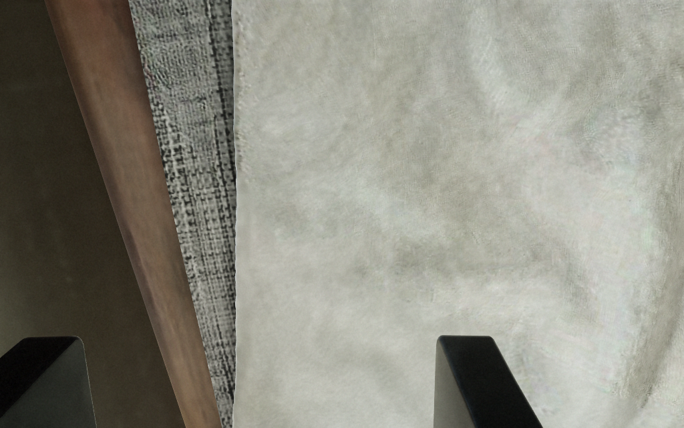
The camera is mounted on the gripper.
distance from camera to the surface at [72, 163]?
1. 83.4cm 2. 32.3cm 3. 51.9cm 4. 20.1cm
2. 32.3cm
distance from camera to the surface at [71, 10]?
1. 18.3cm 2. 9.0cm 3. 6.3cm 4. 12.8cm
1. 18.3cm
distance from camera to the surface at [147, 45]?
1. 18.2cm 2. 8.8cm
1. 18.2cm
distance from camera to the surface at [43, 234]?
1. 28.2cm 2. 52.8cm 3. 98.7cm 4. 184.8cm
1. 28.2cm
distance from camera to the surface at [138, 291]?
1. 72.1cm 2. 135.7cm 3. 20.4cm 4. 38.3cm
4. 38.3cm
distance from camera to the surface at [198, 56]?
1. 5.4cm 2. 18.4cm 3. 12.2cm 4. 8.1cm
2. 18.4cm
